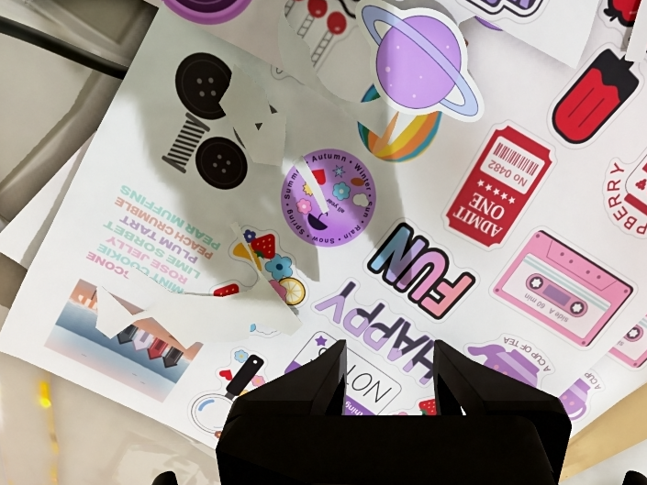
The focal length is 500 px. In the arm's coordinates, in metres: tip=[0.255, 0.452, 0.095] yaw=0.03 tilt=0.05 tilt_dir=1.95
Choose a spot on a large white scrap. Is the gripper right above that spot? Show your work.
Large white scrap: at (185, 328)
Spot straight below the gripper: (389, 324)
Offset right in the image ≈ -0.088 m
Offset up in the image ≈ -0.001 m
Image right, in the arm's axes = (cos(yaw), sin(yaw)) = (cos(0.03), sin(0.03)) = (1.000, 0.030)
Image up, in the arm's axes = (-sin(yaw), cos(yaw)) = (-0.030, 1.000)
Move = offset right × image right + offset up × image up = -0.088 × (1.000, 0.030) + (-0.001) × (-0.030, 1.000) = (-0.088, -0.004) m
Goal = tip + move = (0.255, 0.452) + (-0.088, -0.004) = (0.167, 0.448) m
Distance to move = √((-0.088)² + (-0.004)²) = 0.088 m
Lined up (within 0.02 m)? 0.088 ≥ 0.02, so no
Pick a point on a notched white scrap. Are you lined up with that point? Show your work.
Notched white scrap: at (246, 93)
Spot straight below the gripper: (389, 324)
Offset right in the image ≈ -0.050 m
Offset up in the image ≈ 0.092 m
Image right, in the arm's axes = (cos(yaw), sin(yaw)) = (cos(0.03), sin(0.03)) = (1.000, 0.030)
Image up, in the arm's axes = (-sin(yaw), cos(yaw)) = (-0.030, 1.000)
Move = offset right × image right + offset up × image up = -0.050 × (1.000, 0.030) + 0.092 × (-0.030, 1.000) = (-0.053, 0.090) m
Goal = tip + move = (0.255, 0.452) + (-0.053, 0.090) = (0.202, 0.542) m
Distance to move = √((-0.053)² + 0.090²) = 0.104 m
Lined up (within 0.02 m)? 0.104 ≥ 0.02, so no
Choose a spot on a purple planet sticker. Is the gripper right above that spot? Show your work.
Purple planet sticker: at (422, 71)
Spot straight below the gripper: (389, 324)
Offset right in the image ≈ 0.010 m
Offset up in the image ≈ 0.099 m
Image right, in the arm's axes = (cos(yaw), sin(yaw)) = (cos(0.03), sin(0.03)) = (1.000, 0.030)
Image up, in the arm's axes = (-sin(yaw), cos(yaw)) = (-0.030, 1.000)
Move = offset right × image right + offset up × image up = 0.010 × (1.000, 0.030) + 0.099 × (-0.030, 1.000) = (0.007, 0.099) m
Goal = tip + move = (0.255, 0.452) + (0.007, 0.099) = (0.262, 0.551) m
Distance to move = √(0.007² + 0.099²) = 0.099 m
Lined up (within 0.02 m)? 0.099 ≥ 0.02, so no
